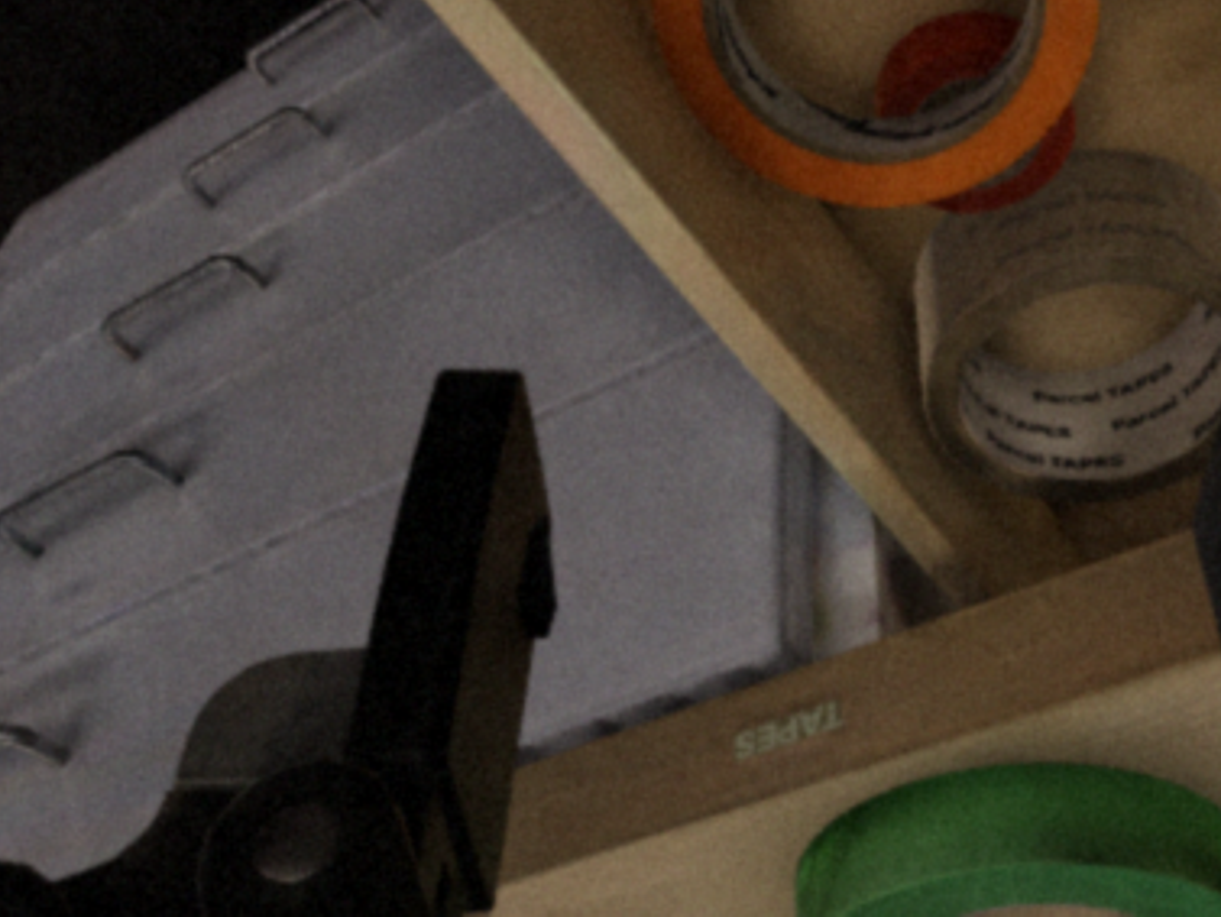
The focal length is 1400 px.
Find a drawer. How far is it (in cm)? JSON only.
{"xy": [367, 218], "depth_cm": 74.5}
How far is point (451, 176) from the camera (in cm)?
71.9
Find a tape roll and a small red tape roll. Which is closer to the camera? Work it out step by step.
Tape roll: pixel (1093, 435), depth ≈ 43.5 cm
Small red tape roll: pixel (969, 34), depth ≈ 36.0 cm
Comparison: 36.0 < 43.5
Answer: small red tape roll
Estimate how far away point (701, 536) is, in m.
0.428
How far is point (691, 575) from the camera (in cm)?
41.8
